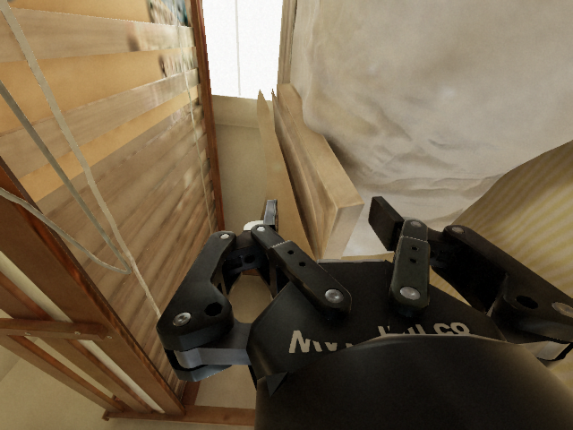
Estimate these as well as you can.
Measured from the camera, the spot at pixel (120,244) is 65 centimeters away.
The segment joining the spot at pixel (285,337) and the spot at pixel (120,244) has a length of 76 centimeters.
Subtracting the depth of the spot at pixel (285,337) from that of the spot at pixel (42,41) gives 33 centimeters.
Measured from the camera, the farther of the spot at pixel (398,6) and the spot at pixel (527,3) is the spot at pixel (398,6).
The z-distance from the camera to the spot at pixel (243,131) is 132 centimeters.
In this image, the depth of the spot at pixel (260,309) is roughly 188 centimeters.
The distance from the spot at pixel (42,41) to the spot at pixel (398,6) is 61 centimeters.
